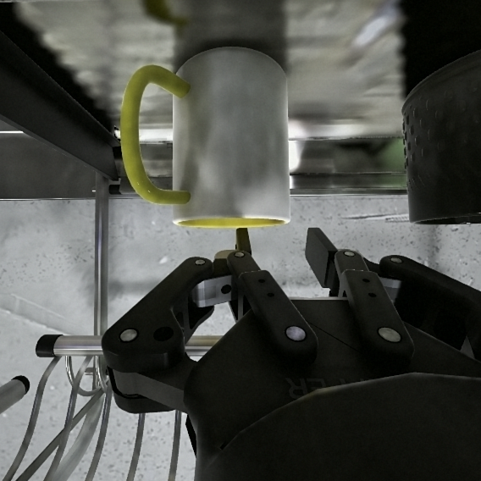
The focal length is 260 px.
In its own frame, the gripper should go toward the dark cup near (462, 163) by 11.4 cm right and 4.8 cm up.
The left/right gap between the gripper fingers and point (100, 152) measures 16.7 cm left.
If you compare point (455, 220) and point (282, 253), the one nearest the gripper jaws is point (455, 220).
In the gripper's forward direction, the gap from the tips to the dark cup near (462, 163) measures 1.3 cm.
To point right at point (100, 152), the image-frame shift for the gripper is up.
Point (100, 152) lies ahead of the gripper tips, along the gripper axis, by 12.8 cm.
